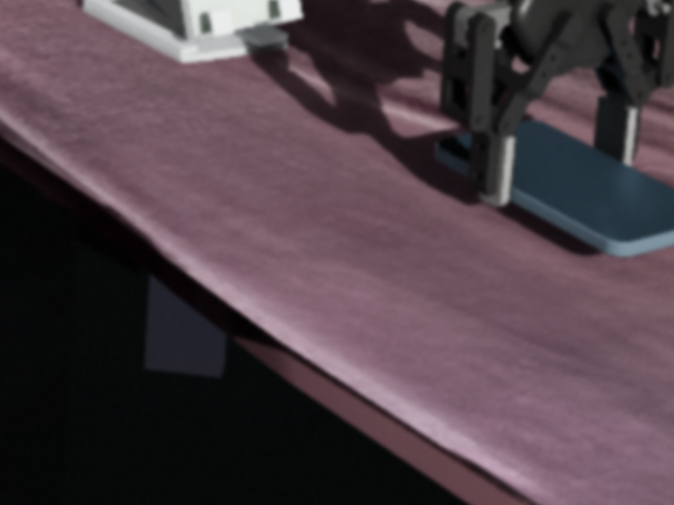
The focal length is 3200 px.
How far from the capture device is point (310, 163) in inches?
64.42

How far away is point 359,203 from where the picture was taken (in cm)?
159.4

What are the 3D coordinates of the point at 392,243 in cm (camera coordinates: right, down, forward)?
(2.7, -0.5, 155.3)

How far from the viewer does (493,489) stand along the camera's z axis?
1.341 metres

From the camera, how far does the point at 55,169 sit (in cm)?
160.1

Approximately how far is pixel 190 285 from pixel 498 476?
236 mm

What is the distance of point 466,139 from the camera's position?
1.628 m

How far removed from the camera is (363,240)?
155.2 centimetres

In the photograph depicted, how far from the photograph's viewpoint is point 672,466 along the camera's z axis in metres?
1.358

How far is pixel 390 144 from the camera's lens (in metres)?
1.676

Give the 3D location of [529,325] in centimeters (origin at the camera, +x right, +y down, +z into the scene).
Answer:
(8.9, 3.3, 147.9)

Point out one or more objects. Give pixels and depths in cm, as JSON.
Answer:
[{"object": "smartphone", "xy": [552, 158], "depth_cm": 161.1}]
